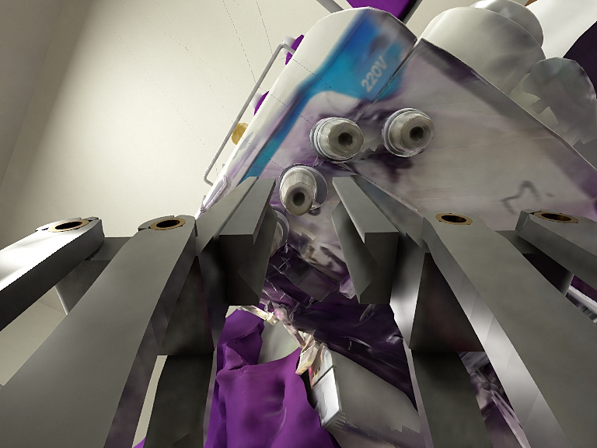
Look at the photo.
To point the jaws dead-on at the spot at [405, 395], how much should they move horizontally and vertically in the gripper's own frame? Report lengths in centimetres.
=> 8.2 centimetres right and 17.1 centimetres down
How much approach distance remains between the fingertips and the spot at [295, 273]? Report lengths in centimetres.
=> 4.3 centimetres
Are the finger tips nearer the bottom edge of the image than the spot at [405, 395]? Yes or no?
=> no
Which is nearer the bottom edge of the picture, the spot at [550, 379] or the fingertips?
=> the spot at [550, 379]
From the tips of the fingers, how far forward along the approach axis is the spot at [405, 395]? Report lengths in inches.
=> 1.3 inches
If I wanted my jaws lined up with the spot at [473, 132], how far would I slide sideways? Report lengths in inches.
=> 4.0 inches right
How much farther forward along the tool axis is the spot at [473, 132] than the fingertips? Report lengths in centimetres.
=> 5.2 centimetres
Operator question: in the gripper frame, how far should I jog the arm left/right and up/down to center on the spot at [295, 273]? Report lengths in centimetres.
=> 0.5 centimetres left and 6.5 centimetres down
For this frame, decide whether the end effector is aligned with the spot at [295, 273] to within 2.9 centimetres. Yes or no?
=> no
